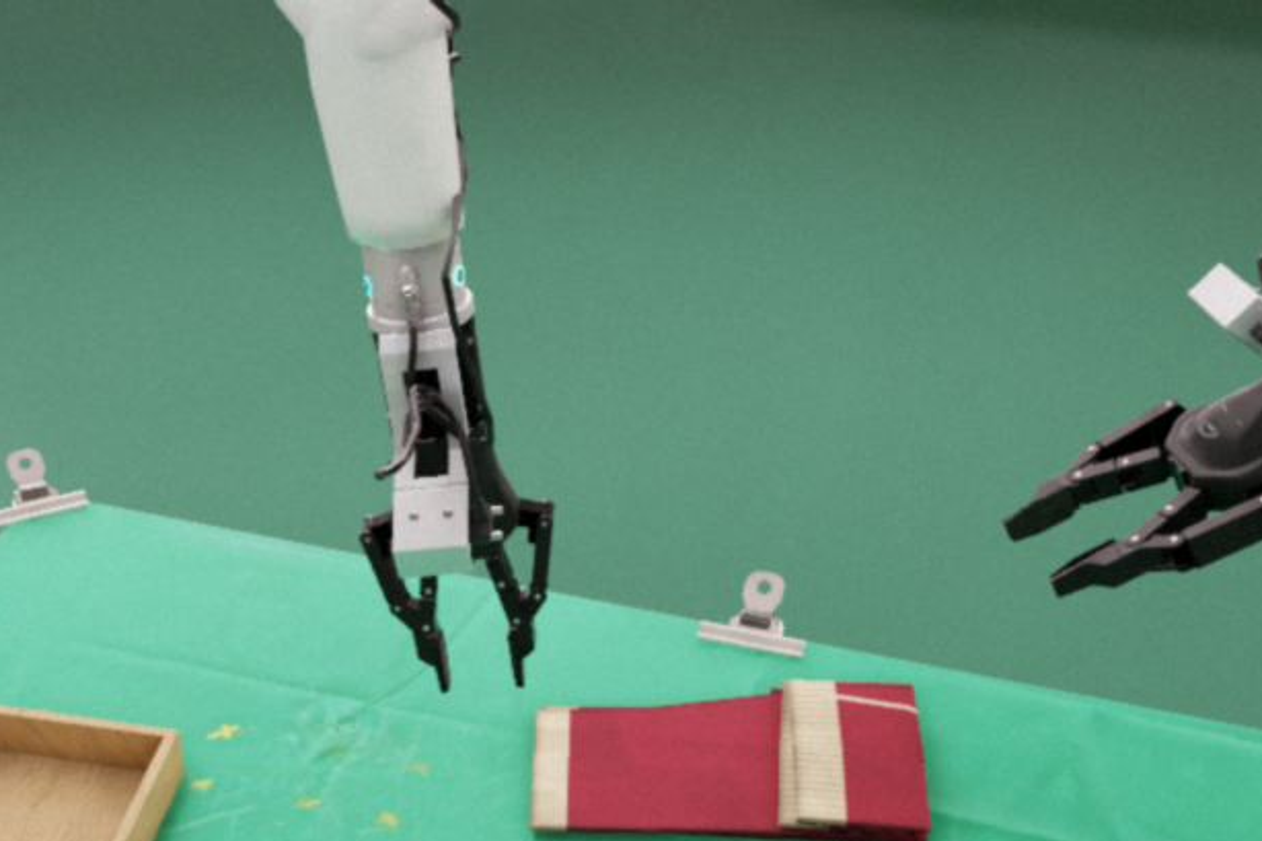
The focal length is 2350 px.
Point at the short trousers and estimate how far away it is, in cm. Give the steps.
Pixel: (858, 737)
Edge pixels: (534, 751), (924, 764)
Size in pixels = √((924 − 534)² + (764 − 751)²) = 390 px
Actual size ≈ 25.8 cm
Distance from the camera = focal length × actual size ÷ size in pixels = 2350 × 25.8 ÷ 390 = 155.5 cm
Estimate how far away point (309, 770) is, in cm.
159.8
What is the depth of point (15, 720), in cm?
159.8
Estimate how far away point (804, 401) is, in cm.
318.8
